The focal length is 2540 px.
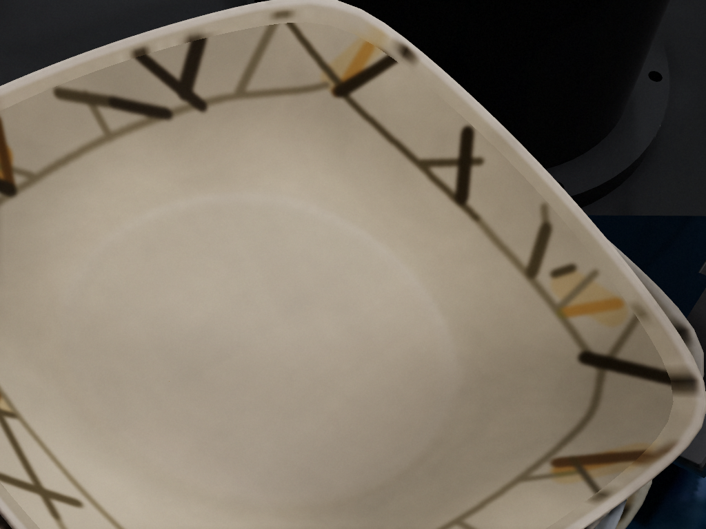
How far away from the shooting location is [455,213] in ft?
2.64

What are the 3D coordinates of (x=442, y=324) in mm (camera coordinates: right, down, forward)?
(28, 18, 784)

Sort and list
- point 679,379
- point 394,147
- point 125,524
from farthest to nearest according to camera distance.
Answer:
point 394,147
point 679,379
point 125,524

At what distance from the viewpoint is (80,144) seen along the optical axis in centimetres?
78.8

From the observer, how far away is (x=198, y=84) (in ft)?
2.66

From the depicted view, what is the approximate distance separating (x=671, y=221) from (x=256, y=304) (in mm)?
218

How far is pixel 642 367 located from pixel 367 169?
11.3 cm

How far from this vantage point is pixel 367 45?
82.9 cm

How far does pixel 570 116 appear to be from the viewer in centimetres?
106.6

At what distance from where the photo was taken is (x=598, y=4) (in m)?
1.01

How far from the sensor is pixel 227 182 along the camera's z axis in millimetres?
802

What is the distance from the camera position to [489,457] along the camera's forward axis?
748mm

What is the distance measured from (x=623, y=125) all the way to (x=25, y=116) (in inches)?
15.76

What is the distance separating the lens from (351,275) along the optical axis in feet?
2.59

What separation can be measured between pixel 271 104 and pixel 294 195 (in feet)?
0.11

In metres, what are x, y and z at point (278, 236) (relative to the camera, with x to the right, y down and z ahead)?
(-0.023, -0.009, 0.794)

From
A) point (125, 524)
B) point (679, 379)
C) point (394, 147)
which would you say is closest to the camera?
point (125, 524)

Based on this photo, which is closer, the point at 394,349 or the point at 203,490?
the point at 203,490

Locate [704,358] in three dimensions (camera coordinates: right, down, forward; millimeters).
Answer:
(109, 29, 792)

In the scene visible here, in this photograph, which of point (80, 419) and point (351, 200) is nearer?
point (80, 419)

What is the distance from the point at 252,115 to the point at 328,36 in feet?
0.13

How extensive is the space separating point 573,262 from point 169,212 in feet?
0.41
